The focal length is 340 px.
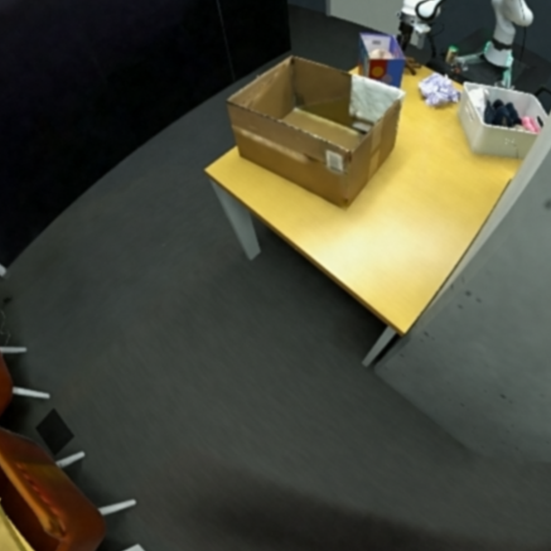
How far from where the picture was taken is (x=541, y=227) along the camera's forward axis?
0.343 m

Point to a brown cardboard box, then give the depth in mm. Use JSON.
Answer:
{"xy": [305, 148], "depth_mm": 943}

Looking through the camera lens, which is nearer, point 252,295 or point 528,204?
point 528,204

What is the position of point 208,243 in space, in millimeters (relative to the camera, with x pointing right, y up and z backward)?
(-389, 180, -1952)

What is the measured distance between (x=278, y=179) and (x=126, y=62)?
1632 mm

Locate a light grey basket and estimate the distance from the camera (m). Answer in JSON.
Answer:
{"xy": [488, 144], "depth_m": 1.071}

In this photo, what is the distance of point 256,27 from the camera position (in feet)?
7.730

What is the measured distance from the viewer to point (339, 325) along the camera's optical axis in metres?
1.668

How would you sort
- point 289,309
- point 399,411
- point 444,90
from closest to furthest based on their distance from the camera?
1. point 444,90
2. point 399,411
3. point 289,309

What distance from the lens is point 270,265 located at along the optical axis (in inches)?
72.88

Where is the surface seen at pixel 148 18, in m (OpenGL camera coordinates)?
(-0.876, 1.674, -1.690)

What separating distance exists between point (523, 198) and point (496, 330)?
329mm

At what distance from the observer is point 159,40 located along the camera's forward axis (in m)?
1.880

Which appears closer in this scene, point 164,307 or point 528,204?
point 528,204

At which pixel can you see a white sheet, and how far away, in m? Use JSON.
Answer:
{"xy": [363, 105], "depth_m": 1.070}

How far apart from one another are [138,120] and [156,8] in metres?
0.854

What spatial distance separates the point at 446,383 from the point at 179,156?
86.10 inches

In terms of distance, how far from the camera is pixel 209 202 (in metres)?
2.082

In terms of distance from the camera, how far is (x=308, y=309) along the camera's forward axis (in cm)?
172.3

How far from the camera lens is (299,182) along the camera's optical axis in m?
1.114
